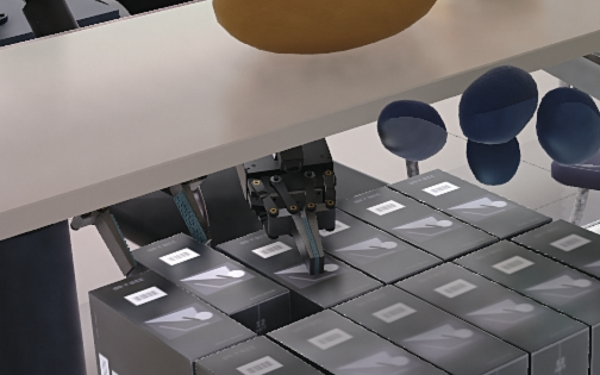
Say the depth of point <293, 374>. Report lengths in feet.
4.5

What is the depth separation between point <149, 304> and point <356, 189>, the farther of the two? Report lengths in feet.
5.1

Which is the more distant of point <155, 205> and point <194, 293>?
point <155, 205>

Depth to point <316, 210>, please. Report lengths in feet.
5.2

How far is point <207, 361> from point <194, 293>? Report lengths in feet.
0.5

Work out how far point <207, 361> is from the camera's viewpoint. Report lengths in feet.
4.6

